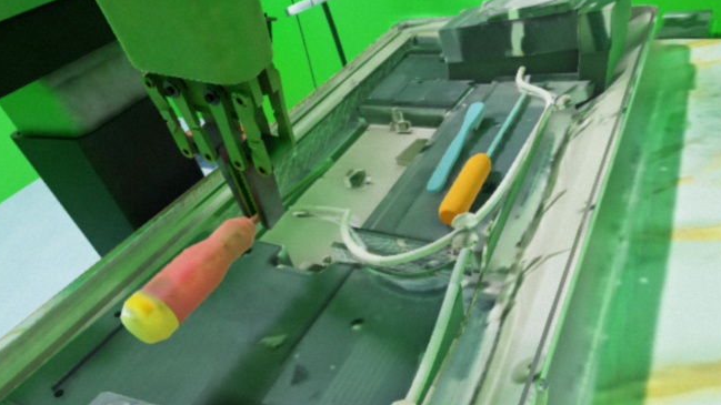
Judging from the image, the red screwdriver at pixel (143, 309) is about 4.1 inches long.
The estimated width of the red screwdriver at pixel (143, 309) is 1.2 inches.
From the lens, the red screwdriver at pixel (143, 309) is about 10.5 inches away.
The vector from the orange screwdriver at pixel (461, 195) to the red screwdriver at pixel (143, 309) has a length of 10.1 inches.
